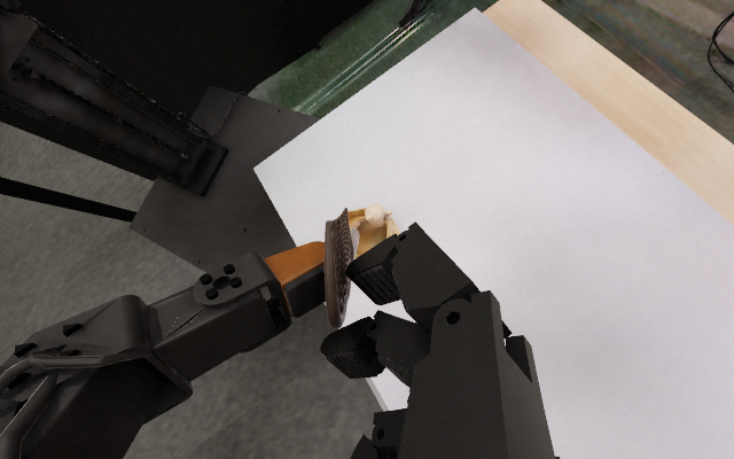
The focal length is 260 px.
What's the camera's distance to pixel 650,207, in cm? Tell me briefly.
Pixel 650,207 sits about 34.3 cm away.
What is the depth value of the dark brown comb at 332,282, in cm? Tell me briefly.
The depth is 9.5 cm.
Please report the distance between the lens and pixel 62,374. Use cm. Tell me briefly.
6.9 cm, roughly.
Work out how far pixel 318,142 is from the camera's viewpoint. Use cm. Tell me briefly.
Somewhere near 46.7 cm.
